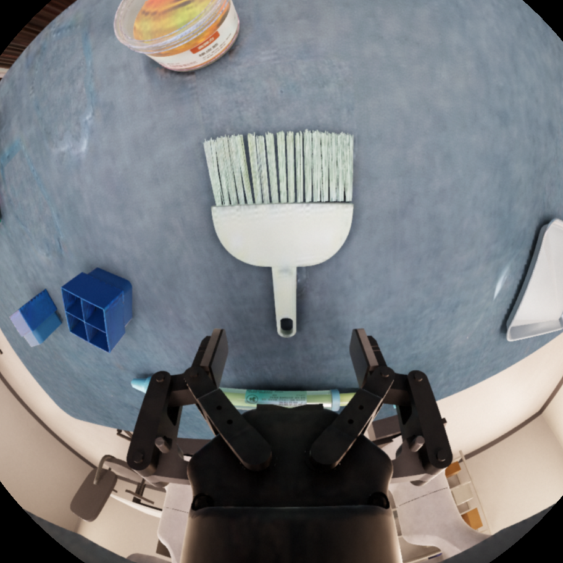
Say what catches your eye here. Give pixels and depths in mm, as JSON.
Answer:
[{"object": "blue box", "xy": [104, 300], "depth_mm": 199}, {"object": "hand brush", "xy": [318, 234], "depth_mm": 207}]

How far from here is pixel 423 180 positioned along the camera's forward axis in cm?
18.8

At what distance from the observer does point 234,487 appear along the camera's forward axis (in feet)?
0.222

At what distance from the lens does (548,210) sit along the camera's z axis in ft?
0.600

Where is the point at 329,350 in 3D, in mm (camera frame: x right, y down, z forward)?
(56, 81, 278)

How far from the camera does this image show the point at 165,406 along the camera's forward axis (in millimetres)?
101

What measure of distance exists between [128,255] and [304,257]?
0.186 m

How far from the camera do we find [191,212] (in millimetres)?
208

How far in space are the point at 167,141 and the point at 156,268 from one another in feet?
0.421

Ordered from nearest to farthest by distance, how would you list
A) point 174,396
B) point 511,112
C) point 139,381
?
point 174,396, point 511,112, point 139,381

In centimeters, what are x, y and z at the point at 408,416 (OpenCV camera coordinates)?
(6.9, 7.5, 10.9)

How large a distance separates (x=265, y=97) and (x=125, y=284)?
234 mm

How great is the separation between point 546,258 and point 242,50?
47.0cm

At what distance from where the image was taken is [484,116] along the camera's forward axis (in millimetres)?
148

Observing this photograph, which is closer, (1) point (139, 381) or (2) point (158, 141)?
(2) point (158, 141)

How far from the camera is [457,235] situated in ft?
0.688

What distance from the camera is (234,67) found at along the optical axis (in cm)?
14.8
